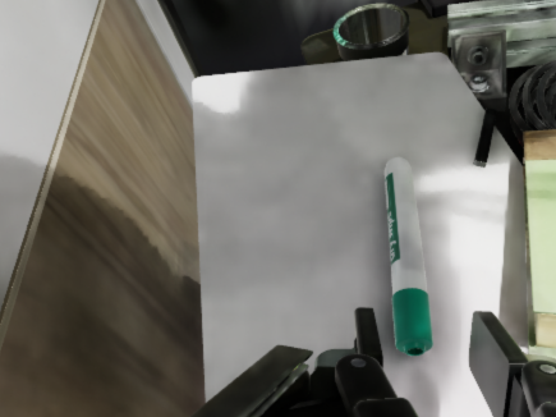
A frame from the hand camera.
**Question:** Of point (150, 216) and the marker near (416, 278), which one is farther from the camera?
(1) point (150, 216) (2) the marker near (416, 278)
**Answer:** 1

**Question:** What distance separates point (220, 92) from the camera?
(1) 34.8 cm (2) 51.4 cm
**Answer:** 1

**Question:** Please tell me whether the thin black strip near (483, 150) or point (440, 79) is farther from the camera.
(1) point (440, 79) (2) the thin black strip near (483, 150)
**Answer:** 1

**Question:** which is nearer, point (382, 70) or point (444, 361)
(1) point (444, 361) (2) point (382, 70)
**Answer:** 1

